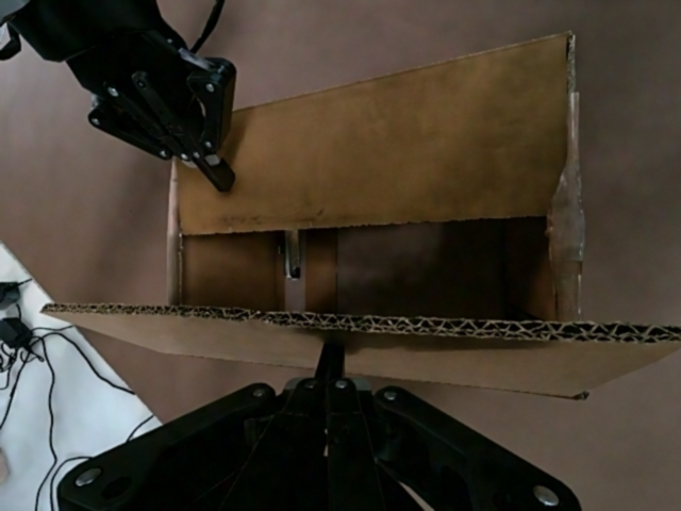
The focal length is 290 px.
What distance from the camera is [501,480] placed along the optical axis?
70mm

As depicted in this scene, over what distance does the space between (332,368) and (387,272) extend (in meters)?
0.287

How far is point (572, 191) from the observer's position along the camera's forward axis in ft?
0.608

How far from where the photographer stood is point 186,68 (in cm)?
18.4

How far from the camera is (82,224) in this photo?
2.196 feet

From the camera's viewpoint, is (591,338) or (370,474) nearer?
(370,474)

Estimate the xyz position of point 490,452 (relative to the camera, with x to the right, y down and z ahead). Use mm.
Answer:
(40, 53, 79)

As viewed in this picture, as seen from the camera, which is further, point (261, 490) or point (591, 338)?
point (591, 338)

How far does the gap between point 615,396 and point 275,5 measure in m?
0.753

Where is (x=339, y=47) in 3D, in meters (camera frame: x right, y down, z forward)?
(-0.001, -0.331, 0.463)

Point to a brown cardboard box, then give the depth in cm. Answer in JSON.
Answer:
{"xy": [286, 174], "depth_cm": 25.9}

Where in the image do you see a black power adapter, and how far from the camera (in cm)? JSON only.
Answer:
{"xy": [12, 325], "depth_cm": 71.8}

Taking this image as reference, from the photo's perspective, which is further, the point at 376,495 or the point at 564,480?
the point at 564,480

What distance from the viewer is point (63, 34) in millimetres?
148

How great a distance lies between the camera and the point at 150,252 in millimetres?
590

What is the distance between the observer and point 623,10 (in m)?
0.340

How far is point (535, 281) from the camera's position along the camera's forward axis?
24.2cm

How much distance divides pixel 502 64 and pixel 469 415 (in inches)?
15.25

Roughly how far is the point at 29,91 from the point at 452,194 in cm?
113.0
